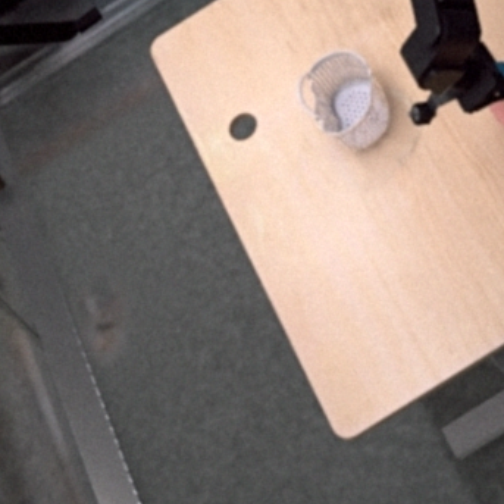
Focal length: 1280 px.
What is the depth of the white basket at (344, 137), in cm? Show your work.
Actual size ≈ 15.3 cm
Edges: (316, 63), (379, 137)
Apparent size = √((379 - 316)² + (137 - 63)²) = 97 px
Depth = focal length · actual size / apparent size = 1280 · 15.3 / 97 = 201.9 cm
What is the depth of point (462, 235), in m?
1.905
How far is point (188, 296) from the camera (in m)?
2.710
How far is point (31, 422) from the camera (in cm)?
269.8
